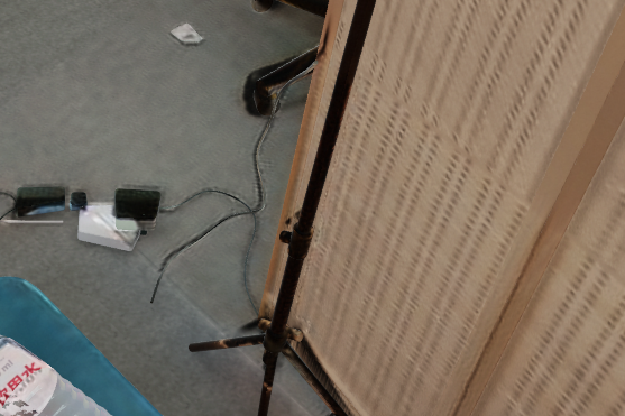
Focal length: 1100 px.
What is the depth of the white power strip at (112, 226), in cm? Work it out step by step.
Physical size ≈ 13.5 cm
Endpoints: (78, 218), (146, 234)
Apparent size = sqrt((146 - 78)^2 + (234 - 218)^2) = 70 px
Depth = focal length * physical size / apparent size = 1100 * 13.5 / 70 = 212.1 cm
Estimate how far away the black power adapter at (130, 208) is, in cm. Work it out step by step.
Physical size ≈ 8.6 cm
Endpoints: (114, 208), (159, 210)
Apparent size = sqrt((159 - 114)^2 + (210 - 208)^2) = 45 px
Depth = focal length * physical size / apparent size = 1100 * 8.6 / 45 = 210.2 cm
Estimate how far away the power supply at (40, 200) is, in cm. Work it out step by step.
Physical size ≈ 9.4 cm
Endpoints: (15, 202), (65, 200)
Apparent size = sqrt((65 - 15)^2 + (202 - 200)^2) = 50 px
Depth = focal length * physical size / apparent size = 1100 * 9.4 / 50 = 206.8 cm
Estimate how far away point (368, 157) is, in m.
1.591
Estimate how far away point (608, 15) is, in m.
1.144
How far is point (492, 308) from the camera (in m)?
1.473
